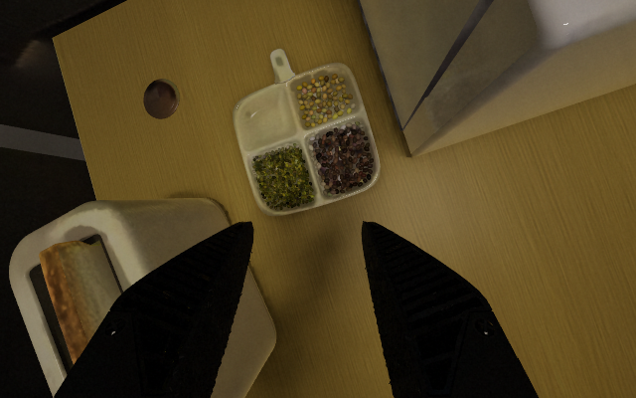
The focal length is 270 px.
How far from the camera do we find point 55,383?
0.218m

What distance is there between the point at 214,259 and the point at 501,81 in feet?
0.447

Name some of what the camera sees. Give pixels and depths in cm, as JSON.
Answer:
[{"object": "white divided plate", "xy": [263, 116], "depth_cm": 36.2}]

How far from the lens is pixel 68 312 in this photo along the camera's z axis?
0.582 ft

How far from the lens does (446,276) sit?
3.33 inches

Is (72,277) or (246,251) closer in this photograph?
(246,251)

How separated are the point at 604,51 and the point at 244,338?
1.086ft

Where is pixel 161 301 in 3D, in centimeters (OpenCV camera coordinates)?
(-4.8, 3.2, 8.2)

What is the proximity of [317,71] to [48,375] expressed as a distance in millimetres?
394

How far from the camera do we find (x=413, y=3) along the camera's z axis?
172 mm

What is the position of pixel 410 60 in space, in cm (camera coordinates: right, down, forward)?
(7.4, -11.0, 21.1)

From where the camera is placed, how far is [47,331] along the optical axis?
0.220 m

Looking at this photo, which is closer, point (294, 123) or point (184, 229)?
point (184, 229)

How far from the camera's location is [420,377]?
60 millimetres

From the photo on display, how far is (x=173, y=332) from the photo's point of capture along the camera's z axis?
0.069 meters

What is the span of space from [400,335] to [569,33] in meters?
0.104

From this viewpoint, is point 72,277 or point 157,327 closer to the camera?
point 157,327

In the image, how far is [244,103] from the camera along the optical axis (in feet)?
1.157
